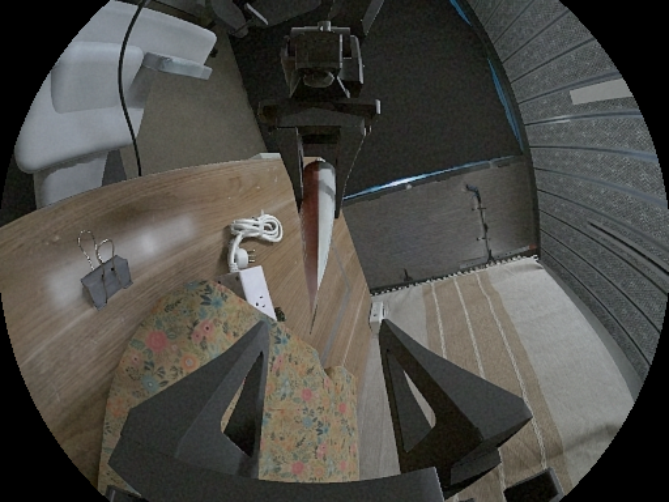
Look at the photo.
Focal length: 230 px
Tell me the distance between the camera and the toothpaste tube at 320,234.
5.9 inches
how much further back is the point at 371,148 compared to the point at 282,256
53.7 inches
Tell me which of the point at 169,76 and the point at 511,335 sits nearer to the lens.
The point at 511,335
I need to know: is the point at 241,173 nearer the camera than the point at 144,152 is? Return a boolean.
True
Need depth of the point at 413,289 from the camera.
41.9 inches
